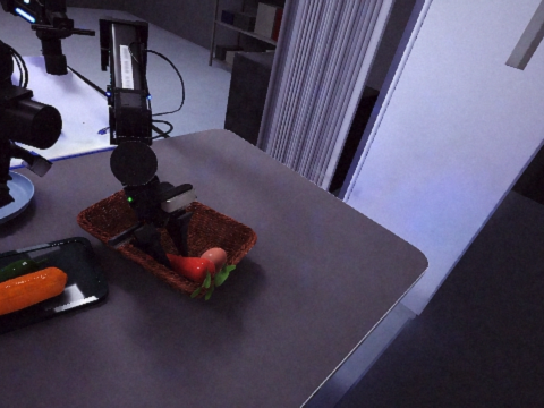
The estimated depth of the corn @ <5, 298> from the camera is 47.9 cm.
Looking through the camera, the carrot @ <205, 265> is about 56.0 cm away.
From where the picture was taken, the surface at <254, 385> is about 50.2 cm away.
The corn @ <5, 298> and the carrot @ <205, 265> are 27.8 cm apart.
The distance from the camera to the surface at <398, 286> is 74.1 cm.
Measured from the camera, the surface at <26, 268> is 53.4 cm away.
The surface at <71, 302> has a depth from the camera of 54.1 cm.
The straight-line distance between the surface at <398, 286> and the surface at <110, 256> is 57.2 cm.
